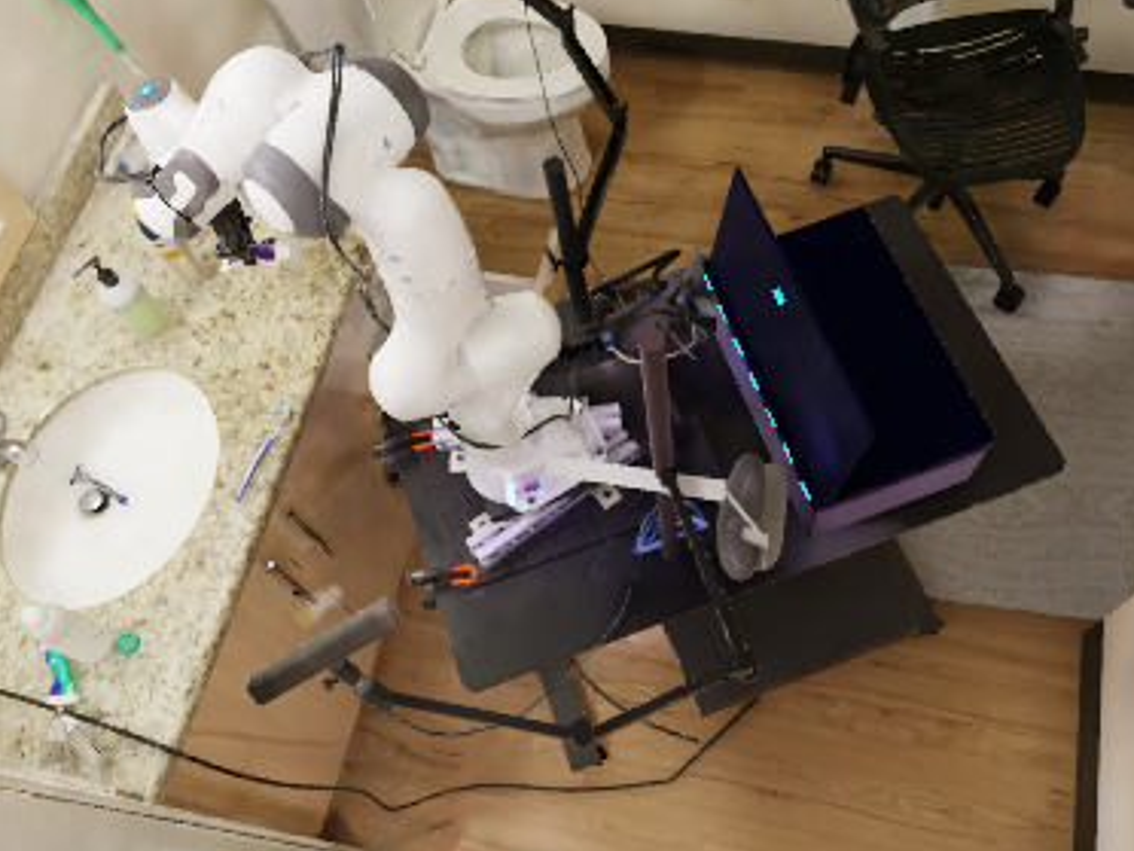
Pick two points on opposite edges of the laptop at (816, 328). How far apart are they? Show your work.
True size ~ 29.2 cm
Opposite edges: (744, 363), (907, 286)
Apparent size = sqrt((907 - 744)**2 + (363 - 286)**2) = 180 px
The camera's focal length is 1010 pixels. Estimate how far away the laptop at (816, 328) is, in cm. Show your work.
Distance = focal length * true size / apparent size = 1010 * 29.2 / 180 = 163.8 cm
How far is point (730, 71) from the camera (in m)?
2.964
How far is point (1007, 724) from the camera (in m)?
2.145
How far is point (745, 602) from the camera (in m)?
2.144
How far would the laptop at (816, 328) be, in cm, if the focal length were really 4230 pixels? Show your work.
Distance = focal length * true size / apparent size = 4230 * 29.2 / 180 = 686.2 cm
